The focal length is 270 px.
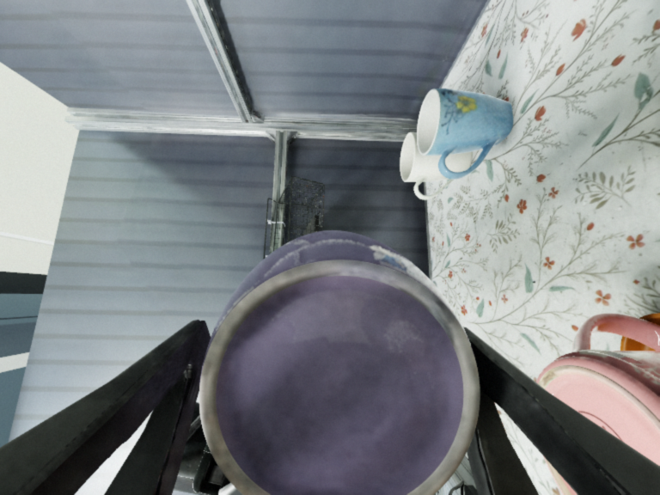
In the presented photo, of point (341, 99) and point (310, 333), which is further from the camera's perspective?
point (341, 99)

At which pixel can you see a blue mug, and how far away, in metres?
[462,127], 0.337 metres

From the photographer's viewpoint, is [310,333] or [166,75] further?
[166,75]

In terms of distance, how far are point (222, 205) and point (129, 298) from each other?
31.7 centimetres

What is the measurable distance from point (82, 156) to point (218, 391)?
0.95 m

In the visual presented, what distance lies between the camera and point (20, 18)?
46.4 centimetres

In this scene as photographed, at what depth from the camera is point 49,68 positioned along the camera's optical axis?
1.869 ft

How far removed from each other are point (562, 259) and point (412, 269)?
0.971 feet

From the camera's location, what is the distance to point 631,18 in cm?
21.6

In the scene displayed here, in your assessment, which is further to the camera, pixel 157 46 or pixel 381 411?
pixel 157 46

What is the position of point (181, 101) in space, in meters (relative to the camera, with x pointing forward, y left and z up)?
(0.664, 0.371, 0.365)

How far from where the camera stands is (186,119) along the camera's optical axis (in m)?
0.71

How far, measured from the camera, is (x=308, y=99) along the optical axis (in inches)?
25.97

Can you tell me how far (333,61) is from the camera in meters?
0.56

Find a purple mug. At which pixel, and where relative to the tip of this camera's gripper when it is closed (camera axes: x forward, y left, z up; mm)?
(338, 362), offset (-30, -2, 3)

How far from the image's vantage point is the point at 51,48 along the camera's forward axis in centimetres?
52.3

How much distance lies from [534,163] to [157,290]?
0.78 m

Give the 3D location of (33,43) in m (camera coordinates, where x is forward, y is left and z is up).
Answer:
(0.511, 0.571, 0.393)

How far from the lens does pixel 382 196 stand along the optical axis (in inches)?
28.43
